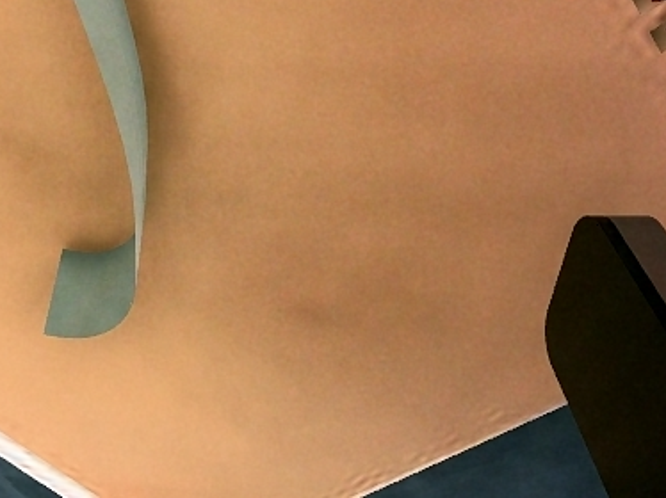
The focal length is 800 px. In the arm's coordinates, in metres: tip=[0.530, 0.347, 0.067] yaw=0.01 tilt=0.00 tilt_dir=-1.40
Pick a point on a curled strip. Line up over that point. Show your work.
Curled strip: at (88, 283)
Spot straight below the gripper: (207, 125)
Error right in the picture ≈ -0.020 m
Error up in the picture ≈ -0.025 m
Picture right, in the arm's axes = (cos(yaw), sin(yaw)) = (cos(0.01), sin(0.01)) = (1.000, 0.010)
Picture up, in the arm's axes = (-sin(yaw), cos(yaw)) = (-0.010, 1.000)
Move = error right * picture right + error up * picture up = -0.020 * (1.000, 0.010) + (-0.025) * (-0.010, 1.000) = (-0.020, -0.025) m
New position = tip + move = (0.530, 0.347) + (-0.020, -0.025) = (0.510, 0.322) m
Distance to move = sqrt((-0.020)^2 + (-0.025)^2) = 0.032 m
Lined up before the move (within 0.02 m)? 0.032 >= 0.02, so no
